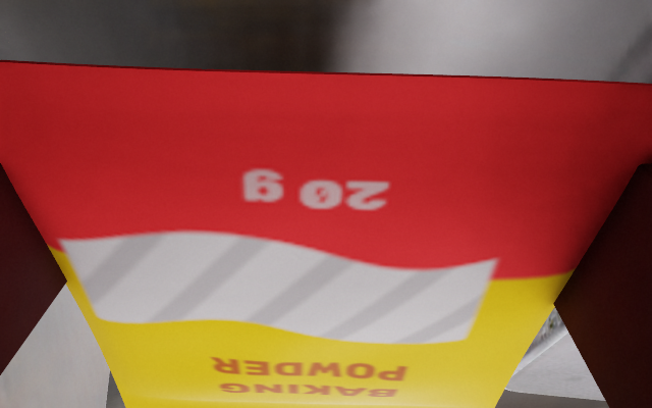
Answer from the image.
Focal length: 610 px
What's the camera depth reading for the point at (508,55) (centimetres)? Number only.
12.8
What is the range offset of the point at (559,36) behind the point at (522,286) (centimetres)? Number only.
5.4
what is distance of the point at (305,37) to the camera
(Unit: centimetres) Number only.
12.6
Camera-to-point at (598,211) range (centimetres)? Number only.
6.2
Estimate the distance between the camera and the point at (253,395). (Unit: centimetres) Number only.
9.8
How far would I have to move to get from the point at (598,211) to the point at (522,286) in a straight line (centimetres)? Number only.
1.3
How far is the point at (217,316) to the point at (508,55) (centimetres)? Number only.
8.7
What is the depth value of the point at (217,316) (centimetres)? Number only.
7.5
